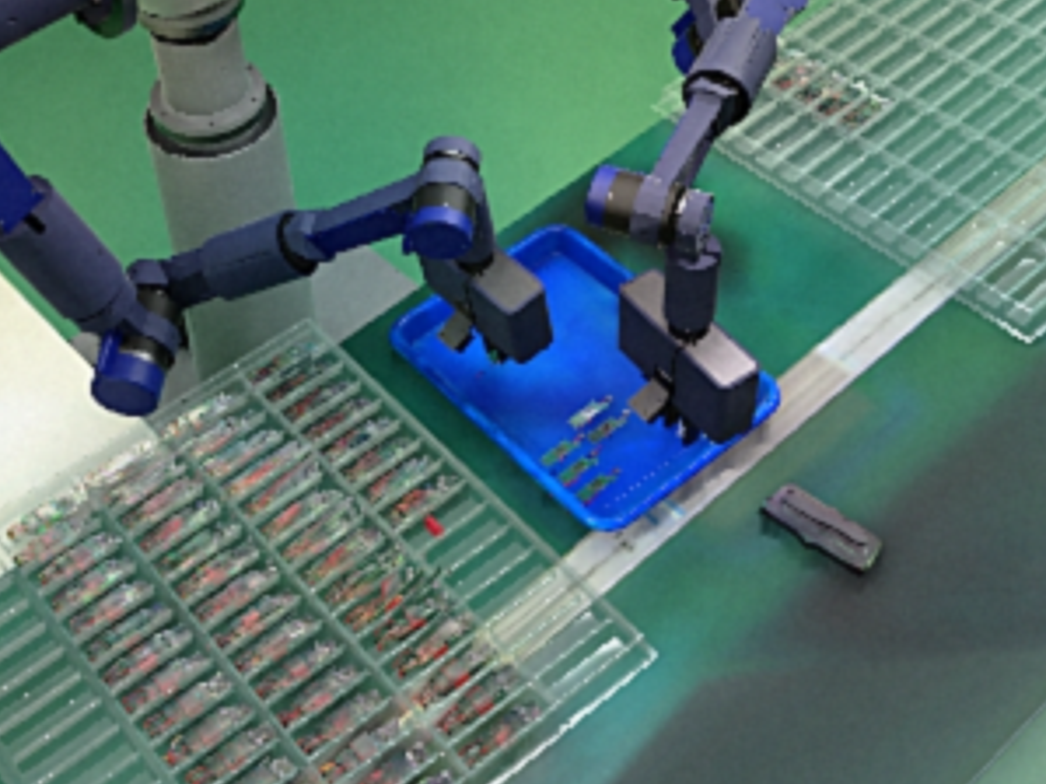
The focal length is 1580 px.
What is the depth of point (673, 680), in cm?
136.2
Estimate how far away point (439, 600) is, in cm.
141.7
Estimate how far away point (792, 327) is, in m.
1.622
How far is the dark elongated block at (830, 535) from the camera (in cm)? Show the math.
Physical span: about 10.1 cm
Endpoints: (770, 497), (870, 560)
Apparent span = sqrt((870 - 770)^2 + (560 - 497)^2) = 118 px
Distance = focal length * physical span / apparent span = 1580 * 10.1 / 118 = 135.2 cm
